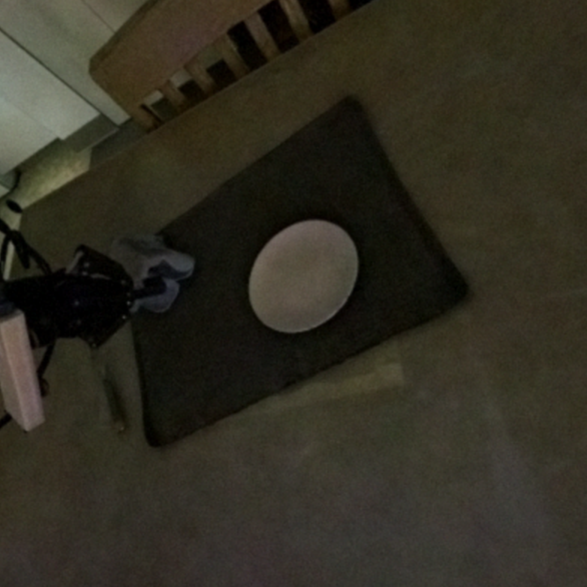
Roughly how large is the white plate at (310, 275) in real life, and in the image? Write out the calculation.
Physical span ≈ 13.9 cm
Edge pixels: (260, 319), (346, 233)
Apparent span = √((346 - 260)² + (319 - 233)²) = 122 px
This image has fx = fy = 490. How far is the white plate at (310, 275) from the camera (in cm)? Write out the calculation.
Depth = focal length · physical span / apparent span = 490 · 13.9 / 122 = 55.8 cm
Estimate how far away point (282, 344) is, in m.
0.565
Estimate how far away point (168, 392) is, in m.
0.647
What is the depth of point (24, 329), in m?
0.394
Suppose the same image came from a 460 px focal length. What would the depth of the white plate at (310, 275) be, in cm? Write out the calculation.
Depth = focal length · physical span / apparent span = 460 · 13.9 / 122 = 52.4 cm
